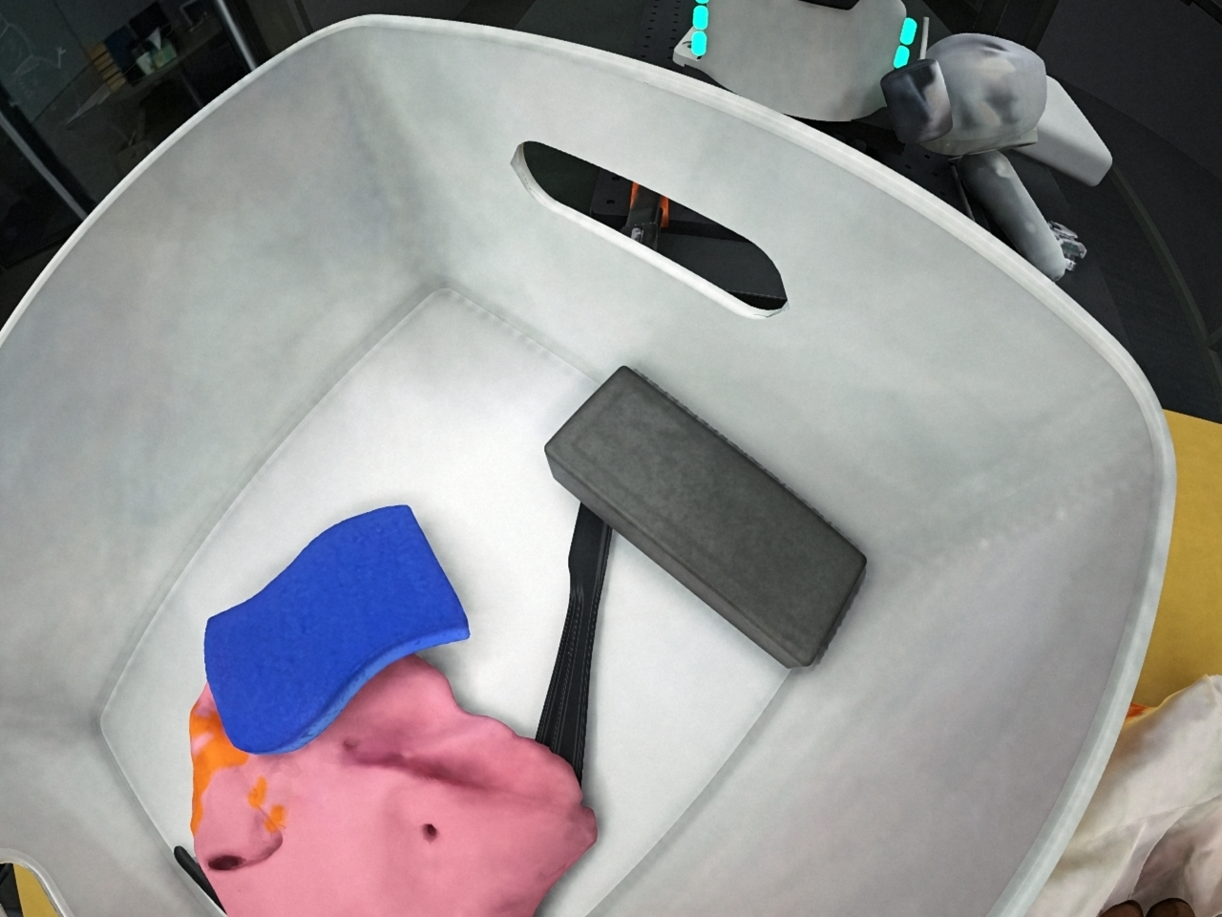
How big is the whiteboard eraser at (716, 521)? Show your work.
Actual span ≈ 12.9 cm
Endpoints: (577, 409), (837, 619)
Apparent span = sqrt((837 - 577)^2 + (619 - 409)^2) = 334 px
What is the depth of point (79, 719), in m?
0.168
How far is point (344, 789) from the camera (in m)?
0.145
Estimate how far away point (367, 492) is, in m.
0.230
